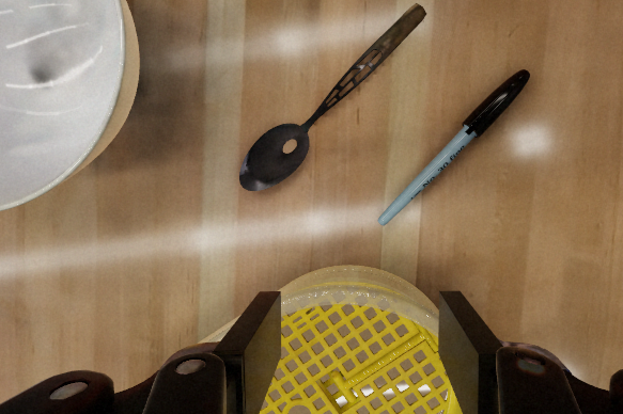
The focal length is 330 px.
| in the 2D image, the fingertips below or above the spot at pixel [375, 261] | Below |
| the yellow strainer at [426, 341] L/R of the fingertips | Right |
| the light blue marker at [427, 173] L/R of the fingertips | Right |
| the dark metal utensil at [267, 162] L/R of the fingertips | Left |
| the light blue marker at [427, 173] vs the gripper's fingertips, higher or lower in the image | Higher |
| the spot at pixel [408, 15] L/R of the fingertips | Right |
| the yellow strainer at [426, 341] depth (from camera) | 224 millimeters |
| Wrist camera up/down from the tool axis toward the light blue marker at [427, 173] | Up |
